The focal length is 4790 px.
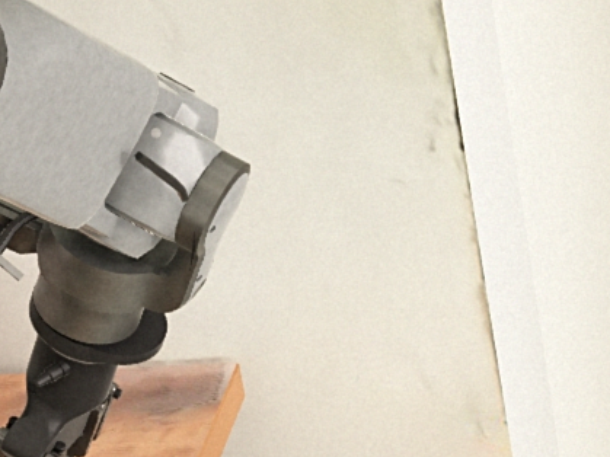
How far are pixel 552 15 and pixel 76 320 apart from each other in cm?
74.0

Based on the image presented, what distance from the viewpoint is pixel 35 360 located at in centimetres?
272.1

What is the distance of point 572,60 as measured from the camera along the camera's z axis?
3393mm

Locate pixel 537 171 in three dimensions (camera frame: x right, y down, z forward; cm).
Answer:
(15.7, -3.9, 322.8)

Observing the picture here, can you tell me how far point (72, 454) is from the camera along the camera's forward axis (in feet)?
9.179

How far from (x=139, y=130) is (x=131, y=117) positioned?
0.68 inches

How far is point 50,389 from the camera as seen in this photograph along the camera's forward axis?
271.9 centimetres

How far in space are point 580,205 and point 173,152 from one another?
0.854 meters

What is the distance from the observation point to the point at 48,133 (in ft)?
8.029

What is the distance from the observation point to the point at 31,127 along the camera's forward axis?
7.972 feet

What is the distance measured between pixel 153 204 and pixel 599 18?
3.240 ft

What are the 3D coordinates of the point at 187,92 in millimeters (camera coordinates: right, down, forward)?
(-64, -74, 2605)

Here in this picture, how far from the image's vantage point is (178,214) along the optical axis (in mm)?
2599

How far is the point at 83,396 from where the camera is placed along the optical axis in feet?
8.924

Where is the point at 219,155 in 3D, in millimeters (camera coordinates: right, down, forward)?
(-47, -40, 2609)

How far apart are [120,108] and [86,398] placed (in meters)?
0.273

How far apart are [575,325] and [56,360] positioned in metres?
0.732

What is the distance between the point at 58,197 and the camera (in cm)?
249.2
